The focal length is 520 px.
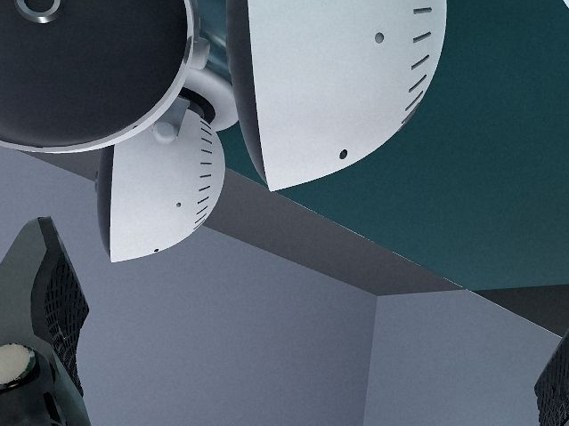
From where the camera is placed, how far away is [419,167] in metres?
0.465

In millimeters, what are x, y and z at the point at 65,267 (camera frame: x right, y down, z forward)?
(-46, 11, 113)

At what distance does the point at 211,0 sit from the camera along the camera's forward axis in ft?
1.052

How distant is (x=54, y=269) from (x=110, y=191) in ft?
0.772

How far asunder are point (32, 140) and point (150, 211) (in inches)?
5.37

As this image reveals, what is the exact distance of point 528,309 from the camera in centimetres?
85.8

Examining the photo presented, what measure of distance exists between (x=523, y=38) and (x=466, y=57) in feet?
0.118

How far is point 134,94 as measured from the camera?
218mm

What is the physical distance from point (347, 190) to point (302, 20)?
0.387 m

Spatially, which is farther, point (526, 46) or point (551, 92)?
point (551, 92)

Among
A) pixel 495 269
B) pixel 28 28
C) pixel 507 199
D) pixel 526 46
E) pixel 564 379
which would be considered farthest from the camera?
pixel 495 269

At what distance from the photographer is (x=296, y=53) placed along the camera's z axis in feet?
0.533

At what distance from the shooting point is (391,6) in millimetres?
168

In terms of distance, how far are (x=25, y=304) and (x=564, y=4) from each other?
290mm

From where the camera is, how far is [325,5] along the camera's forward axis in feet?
0.527

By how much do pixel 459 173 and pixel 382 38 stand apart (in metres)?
0.321

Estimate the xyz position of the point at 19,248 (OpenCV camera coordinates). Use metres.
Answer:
(-0.054, 0.007, 0.112)

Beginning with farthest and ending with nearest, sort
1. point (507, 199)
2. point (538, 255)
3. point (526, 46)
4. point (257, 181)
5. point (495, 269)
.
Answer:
point (495, 269), point (538, 255), point (257, 181), point (507, 199), point (526, 46)

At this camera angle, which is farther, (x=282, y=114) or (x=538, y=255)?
(x=538, y=255)

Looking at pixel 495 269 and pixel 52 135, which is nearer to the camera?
pixel 52 135

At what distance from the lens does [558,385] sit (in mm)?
113

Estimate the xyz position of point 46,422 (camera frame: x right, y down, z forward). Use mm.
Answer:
(-32, 28, 72)

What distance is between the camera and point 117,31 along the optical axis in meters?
0.215
